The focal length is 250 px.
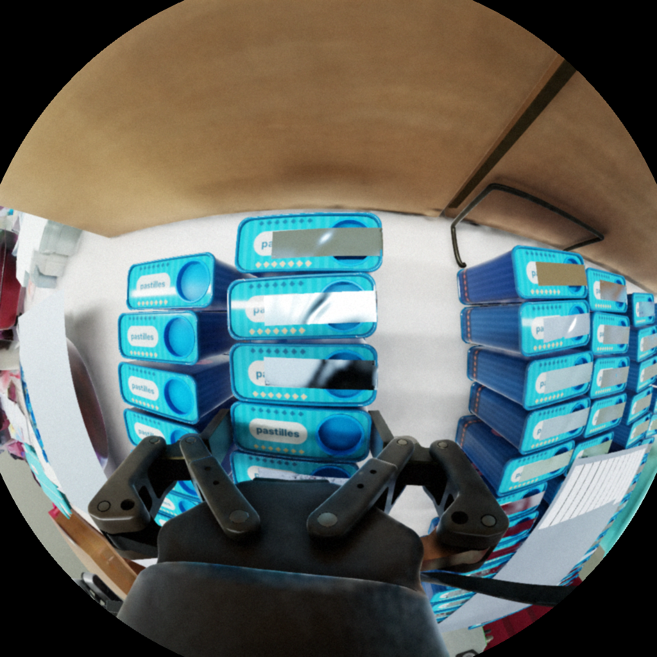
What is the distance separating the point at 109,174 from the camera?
10.6cm

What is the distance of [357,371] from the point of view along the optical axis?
12.6 centimetres

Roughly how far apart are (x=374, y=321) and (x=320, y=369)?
0.04 m

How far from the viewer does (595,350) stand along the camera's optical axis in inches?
4.43

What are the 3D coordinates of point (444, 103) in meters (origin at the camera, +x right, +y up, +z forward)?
(0.053, 0.103, 0.071)

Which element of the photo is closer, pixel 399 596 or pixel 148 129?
pixel 399 596

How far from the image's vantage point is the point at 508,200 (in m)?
0.14

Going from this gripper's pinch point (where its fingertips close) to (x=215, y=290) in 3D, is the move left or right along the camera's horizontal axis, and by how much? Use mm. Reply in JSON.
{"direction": "left", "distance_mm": 49}

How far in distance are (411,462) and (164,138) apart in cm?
21.7

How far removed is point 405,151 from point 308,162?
0.203 feet

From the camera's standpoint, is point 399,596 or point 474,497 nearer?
point 399,596

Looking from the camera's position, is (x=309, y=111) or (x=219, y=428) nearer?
(x=309, y=111)

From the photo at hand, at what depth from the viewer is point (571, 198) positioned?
0.10 metres

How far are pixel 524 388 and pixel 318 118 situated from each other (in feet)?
0.64

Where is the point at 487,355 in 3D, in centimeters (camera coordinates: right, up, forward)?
(13.0, -2.2, 17.2)

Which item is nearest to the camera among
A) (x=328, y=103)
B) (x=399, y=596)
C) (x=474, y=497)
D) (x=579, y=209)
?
(x=399, y=596)

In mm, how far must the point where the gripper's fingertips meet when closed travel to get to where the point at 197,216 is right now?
220

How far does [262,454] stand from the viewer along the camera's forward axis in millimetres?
133

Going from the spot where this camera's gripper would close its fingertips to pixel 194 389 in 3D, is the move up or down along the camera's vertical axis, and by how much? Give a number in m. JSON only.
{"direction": "up", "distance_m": 0.020}

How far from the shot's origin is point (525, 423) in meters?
0.12

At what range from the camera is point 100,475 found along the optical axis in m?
0.17

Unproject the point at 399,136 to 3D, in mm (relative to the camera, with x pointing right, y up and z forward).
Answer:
(39, 105, 103)

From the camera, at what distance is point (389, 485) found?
77mm

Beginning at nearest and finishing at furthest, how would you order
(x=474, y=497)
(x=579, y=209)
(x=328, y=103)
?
1. (x=474, y=497)
2. (x=328, y=103)
3. (x=579, y=209)

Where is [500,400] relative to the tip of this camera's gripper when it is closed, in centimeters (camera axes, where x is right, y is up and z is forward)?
(15.5, 0.1, 0.1)

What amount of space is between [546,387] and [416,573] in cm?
14.9

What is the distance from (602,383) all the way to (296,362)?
9.89 inches
